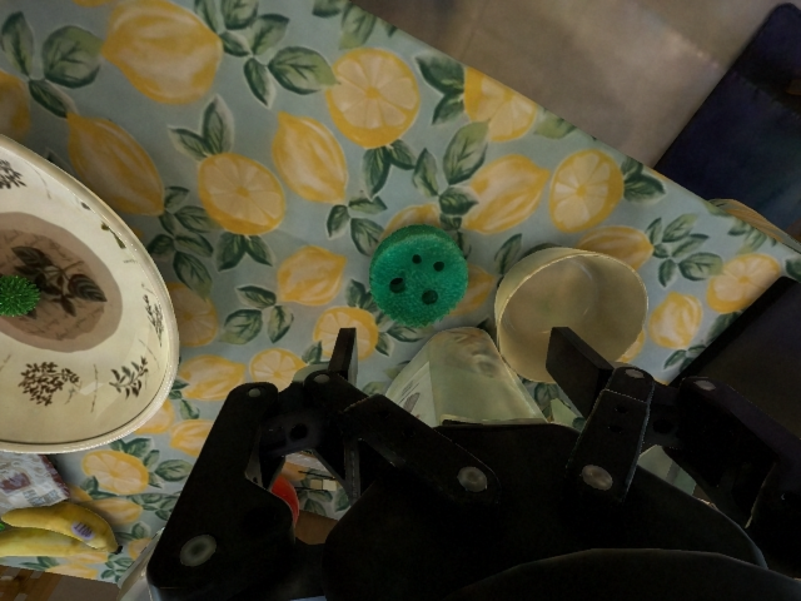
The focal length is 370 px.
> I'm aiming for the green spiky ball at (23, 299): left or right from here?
Left.
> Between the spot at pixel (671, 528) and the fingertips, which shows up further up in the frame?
The fingertips.
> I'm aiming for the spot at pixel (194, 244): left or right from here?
Left.
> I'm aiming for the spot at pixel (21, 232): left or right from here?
Left.
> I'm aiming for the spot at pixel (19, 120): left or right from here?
Left.
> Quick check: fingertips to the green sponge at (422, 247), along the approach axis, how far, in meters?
Approx. 0.179 m.
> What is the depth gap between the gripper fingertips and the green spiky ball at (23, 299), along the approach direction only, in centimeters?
Approx. 18.5 cm.
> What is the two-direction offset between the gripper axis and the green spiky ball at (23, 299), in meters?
0.371 m left, then 0.046 m down.
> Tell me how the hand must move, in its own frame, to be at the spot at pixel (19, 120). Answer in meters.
0.336 m left, then 0.109 m up, then 0.203 m forward.
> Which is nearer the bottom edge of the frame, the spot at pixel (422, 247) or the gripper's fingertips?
The gripper's fingertips.
